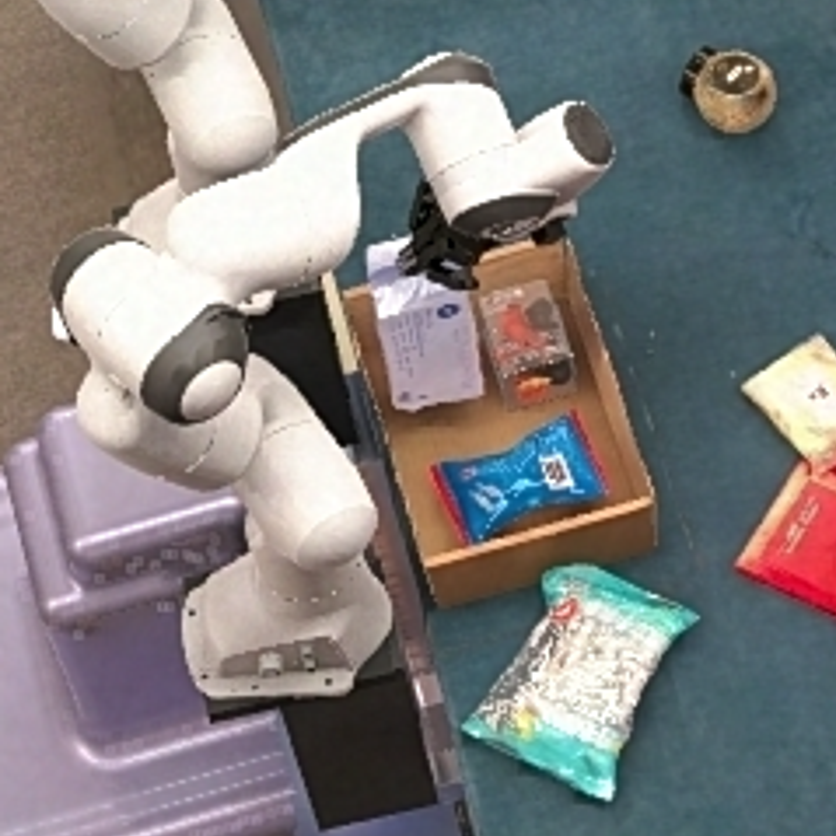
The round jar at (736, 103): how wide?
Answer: 0.10 m
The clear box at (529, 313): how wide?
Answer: 0.09 m
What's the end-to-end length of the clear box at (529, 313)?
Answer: 0.13 m
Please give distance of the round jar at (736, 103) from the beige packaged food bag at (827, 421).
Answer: 0.42 m
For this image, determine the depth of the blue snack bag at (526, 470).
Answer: 4.12 m
